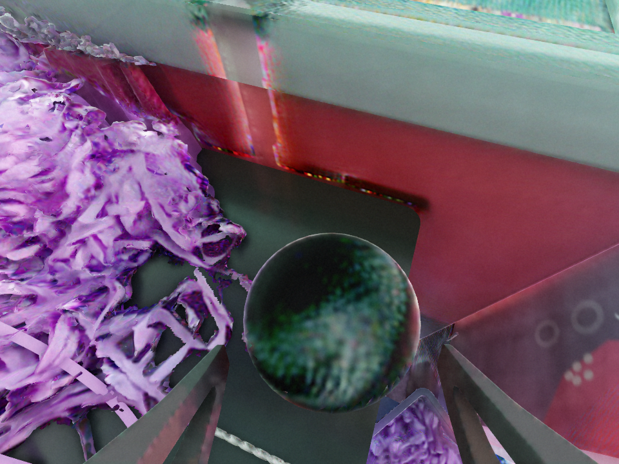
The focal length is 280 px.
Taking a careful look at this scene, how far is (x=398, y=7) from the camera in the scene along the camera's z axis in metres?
0.221

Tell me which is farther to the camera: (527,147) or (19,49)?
(19,49)

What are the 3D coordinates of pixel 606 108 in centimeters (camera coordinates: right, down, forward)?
(20.2, -8.4, 17.5)

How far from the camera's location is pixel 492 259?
0.376 metres

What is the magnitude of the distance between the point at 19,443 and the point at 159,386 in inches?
4.35

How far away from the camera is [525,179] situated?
0.832 feet

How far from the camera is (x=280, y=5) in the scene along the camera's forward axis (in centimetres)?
22.4

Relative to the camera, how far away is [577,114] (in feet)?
0.604

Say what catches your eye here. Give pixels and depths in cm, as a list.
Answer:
- translucent plastic bin [420,392]: 52.3 cm
- silver metal rods [253,451]: 21.5 cm

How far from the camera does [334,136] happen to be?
304mm

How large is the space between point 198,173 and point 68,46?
16.8 cm

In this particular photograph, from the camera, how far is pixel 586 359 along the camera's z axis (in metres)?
0.271

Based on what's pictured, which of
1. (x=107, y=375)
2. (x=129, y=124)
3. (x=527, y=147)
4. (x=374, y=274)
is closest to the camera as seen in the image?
(x=374, y=274)

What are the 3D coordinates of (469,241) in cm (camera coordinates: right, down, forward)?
(22.1, 1.3, 36.4)

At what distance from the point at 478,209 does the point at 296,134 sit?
229 mm

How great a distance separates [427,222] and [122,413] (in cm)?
37.7

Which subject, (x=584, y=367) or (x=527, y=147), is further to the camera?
(x=584, y=367)

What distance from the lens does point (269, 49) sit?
0.238 m
